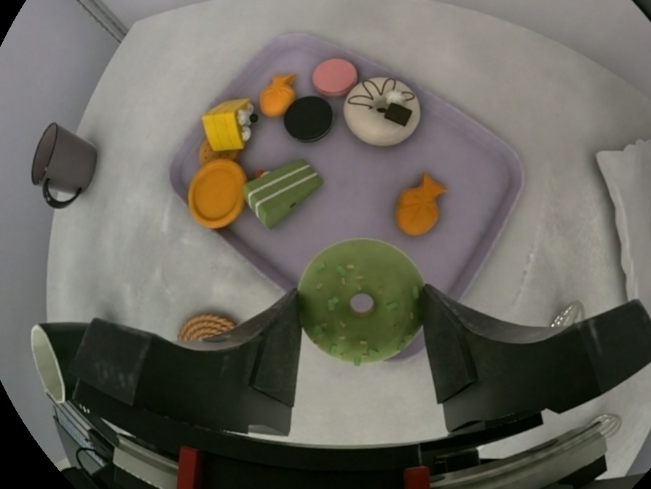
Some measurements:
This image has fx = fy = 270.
- fingertip-to-pink macaron lateral offset: left by 2.4 cm
- the small orange pastry at column 422, row 212 camera distance: 21.1 cm
- jaw tip to the purple gray mug at column 58, row 158 distance: 39.8 cm
- the small orange pastry at column 422, row 212 horizontal side vs hand: right
- fingers to the pink macaron forward along the tool axis: 18.9 cm
